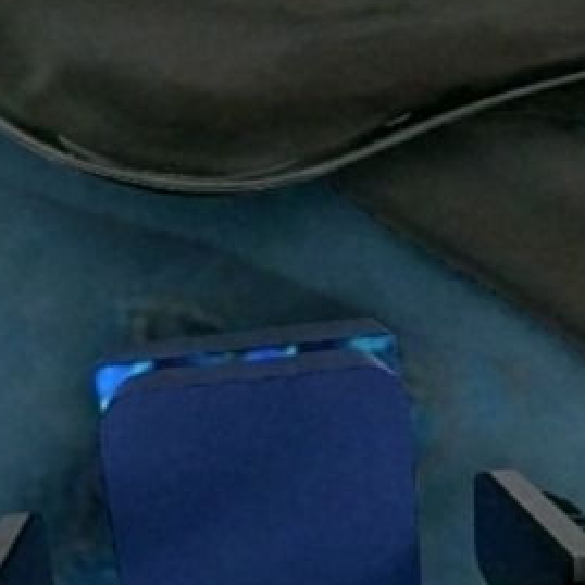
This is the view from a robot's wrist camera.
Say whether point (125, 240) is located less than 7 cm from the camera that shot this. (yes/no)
No.

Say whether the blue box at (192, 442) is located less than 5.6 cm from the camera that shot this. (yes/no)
No.

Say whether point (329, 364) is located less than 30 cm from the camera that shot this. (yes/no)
Yes.

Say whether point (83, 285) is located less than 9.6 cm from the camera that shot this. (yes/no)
No.

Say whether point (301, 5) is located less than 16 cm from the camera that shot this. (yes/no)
Yes.

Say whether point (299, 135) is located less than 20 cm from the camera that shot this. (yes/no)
Yes.

